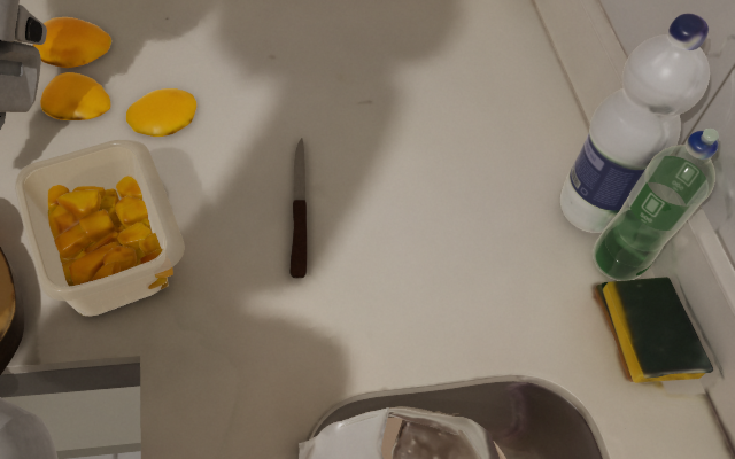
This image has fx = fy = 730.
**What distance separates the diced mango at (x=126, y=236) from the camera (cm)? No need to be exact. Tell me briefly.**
The camera is separated from the diced mango at (x=126, y=236) by 76 cm.

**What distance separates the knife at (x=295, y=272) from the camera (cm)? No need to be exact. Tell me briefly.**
The camera is separated from the knife at (x=295, y=272) by 79 cm.

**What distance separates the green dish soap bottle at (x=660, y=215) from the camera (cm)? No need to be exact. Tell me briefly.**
The camera is separated from the green dish soap bottle at (x=660, y=215) by 71 cm.

